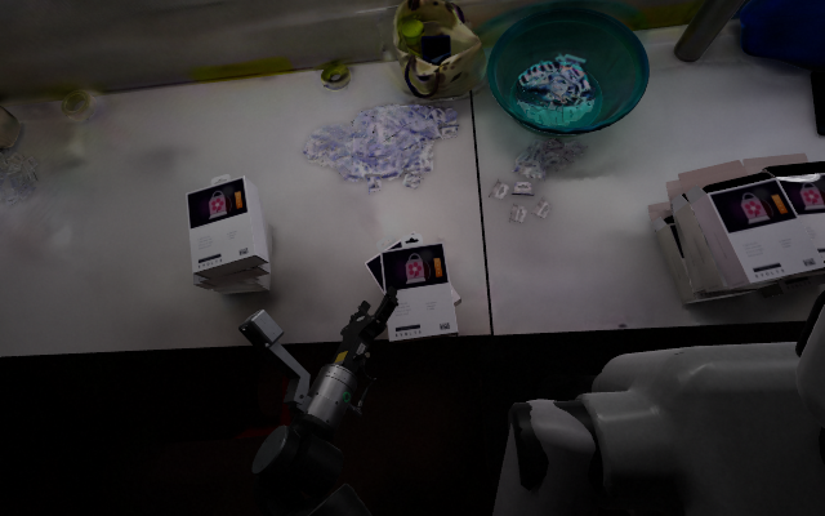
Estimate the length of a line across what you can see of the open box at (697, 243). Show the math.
Actual size: about 23.0 cm
Edges: (670, 180), (717, 290)
Size in the image = sqrt((717 - 670)^2 + (290 - 180)^2) = 120 px
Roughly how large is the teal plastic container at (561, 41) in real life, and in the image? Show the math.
Actual size: about 34.5 cm
Edges: (491, 91), (645, 50)
Size in the image = sqrt((645 - 491)^2 + (91 - 50)^2) = 159 px
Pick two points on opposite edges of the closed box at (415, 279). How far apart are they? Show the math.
Actual size: about 19.6 cm
Edges: (409, 235), (424, 339)
Size in the image = sqrt((424 - 409)^2 + (339 - 235)^2) = 105 px
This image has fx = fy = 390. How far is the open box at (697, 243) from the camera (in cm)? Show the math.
Distance = focal length * actual size / size in the image = 390 * 23.0 / 120 = 74.8 cm
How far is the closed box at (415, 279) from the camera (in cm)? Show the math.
Distance = focal length * actual size / size in the image = 390 * 19.6 / 105 = 72.8 cm
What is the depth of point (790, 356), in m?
0.33
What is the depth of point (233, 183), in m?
0.72
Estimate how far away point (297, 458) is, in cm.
45.6
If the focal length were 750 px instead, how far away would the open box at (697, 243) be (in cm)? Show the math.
Distance = focal length * actual size / size in the image = 750 * 23.0 / 120 = 143.8 cm
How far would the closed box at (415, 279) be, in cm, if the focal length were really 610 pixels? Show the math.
Distance = focal length * actual size / size in the image = 610 * 19.6 / 105 = 113.9 cm
